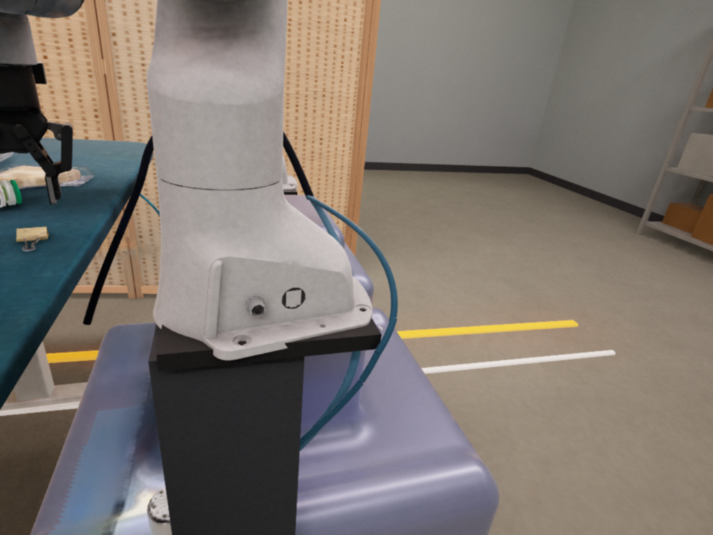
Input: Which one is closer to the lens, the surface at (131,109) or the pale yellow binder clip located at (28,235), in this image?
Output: pale yellow binder clip located at (28,235)
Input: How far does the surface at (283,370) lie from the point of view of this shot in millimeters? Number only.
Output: 426
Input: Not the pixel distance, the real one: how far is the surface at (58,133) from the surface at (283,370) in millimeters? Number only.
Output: 433
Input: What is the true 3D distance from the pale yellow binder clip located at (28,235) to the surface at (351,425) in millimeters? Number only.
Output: 578
